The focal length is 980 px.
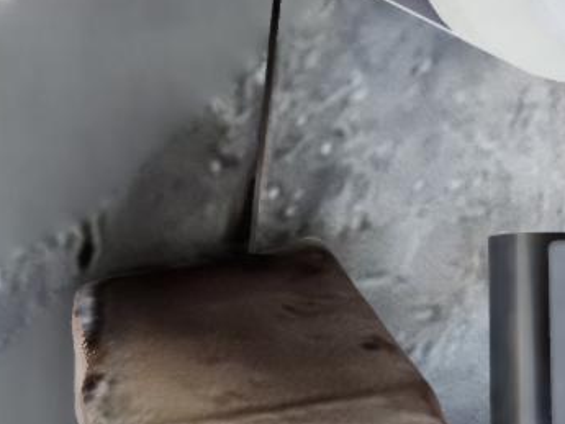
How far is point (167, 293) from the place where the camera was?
248 millimetres

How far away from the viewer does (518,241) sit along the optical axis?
0.13m

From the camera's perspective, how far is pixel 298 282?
9.70 inches

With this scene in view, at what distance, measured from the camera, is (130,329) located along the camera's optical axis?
0.22 m

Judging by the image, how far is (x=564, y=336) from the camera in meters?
0.13

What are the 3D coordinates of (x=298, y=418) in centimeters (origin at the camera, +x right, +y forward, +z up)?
(0.3, 19.0, -3.9)

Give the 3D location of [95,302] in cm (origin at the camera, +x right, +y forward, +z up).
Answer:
(-4.5, 24.2, -2.2)

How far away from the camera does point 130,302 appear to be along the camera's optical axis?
0.789 ft

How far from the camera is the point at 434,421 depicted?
7.39 inches

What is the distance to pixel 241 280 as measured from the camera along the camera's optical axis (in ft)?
0.81

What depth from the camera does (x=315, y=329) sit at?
223mm

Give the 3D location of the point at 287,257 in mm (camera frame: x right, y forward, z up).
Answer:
(1, 258, -12)
